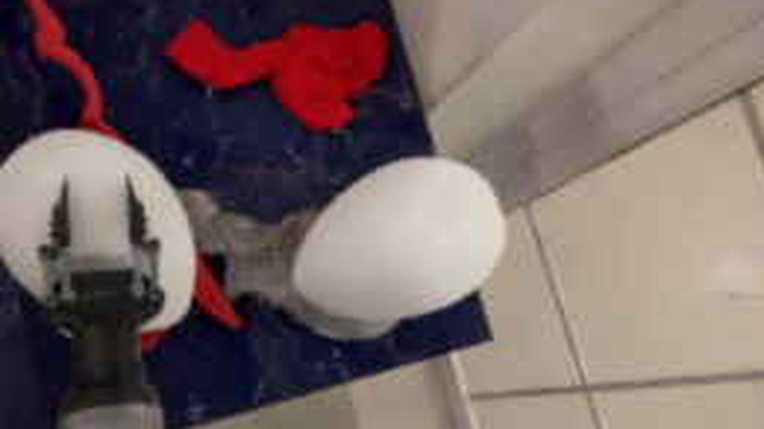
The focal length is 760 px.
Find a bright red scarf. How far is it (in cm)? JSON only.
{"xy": [342, 63], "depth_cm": 101.3}
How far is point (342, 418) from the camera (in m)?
1.73
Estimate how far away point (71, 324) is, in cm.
57.1
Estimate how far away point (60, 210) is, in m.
0.60
